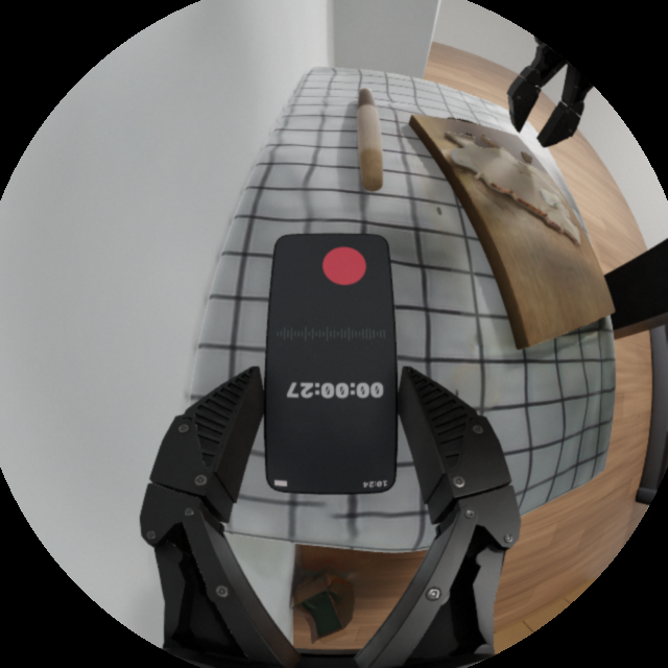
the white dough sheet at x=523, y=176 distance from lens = 18.8 cm
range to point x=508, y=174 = 18.7 cm
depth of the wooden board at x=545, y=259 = 17.1 cm
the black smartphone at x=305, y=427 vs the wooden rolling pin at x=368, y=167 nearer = The black smartphone
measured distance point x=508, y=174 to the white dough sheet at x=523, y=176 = 2.9 cm
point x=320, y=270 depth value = 14.5 cm
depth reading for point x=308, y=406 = 12.9 cm
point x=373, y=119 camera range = 19.6 cm
